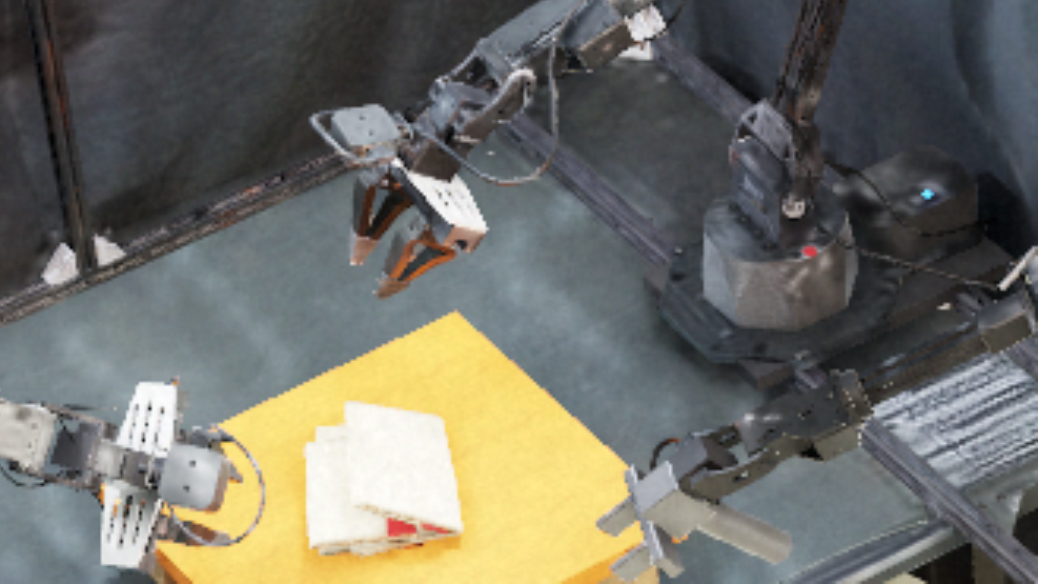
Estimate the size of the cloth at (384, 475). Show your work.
Physical size ~ 12.0 cm
Endpoints: (306, 483), (451, 470)
Size in pixels = sqrt((451 - 306)**2 + (483 - 470)**2) = 146 px
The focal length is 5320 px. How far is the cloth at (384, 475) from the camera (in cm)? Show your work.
Distance = focal length * physical size / size in pixels = 5320 * 12.0 / 146 = 437.3 cm
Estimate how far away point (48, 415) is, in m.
4.17
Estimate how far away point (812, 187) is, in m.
4.54
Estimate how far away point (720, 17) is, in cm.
494.6
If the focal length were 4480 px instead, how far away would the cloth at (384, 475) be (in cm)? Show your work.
Distance = focal length * physical size / size in pixels = 4480 * 12.0 / 146 = 368.2 cm
